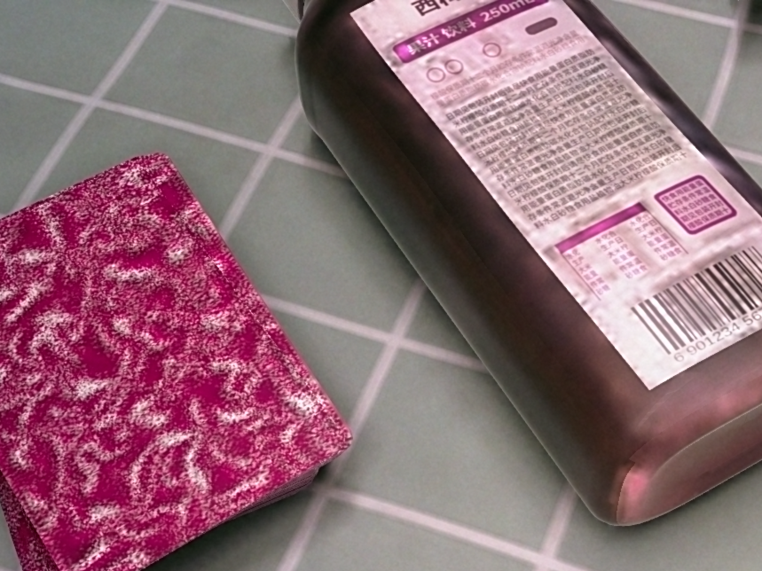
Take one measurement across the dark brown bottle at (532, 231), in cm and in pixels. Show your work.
Physical size: about 6.5 cm
Endpoints: (438, 301), (695, 114)
Size in pixels = sqrt((695 - 438)^2 + (301 - 114)^2) = 318 px
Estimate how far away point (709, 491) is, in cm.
27.5
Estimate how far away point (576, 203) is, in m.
0.262
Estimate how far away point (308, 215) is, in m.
0.312
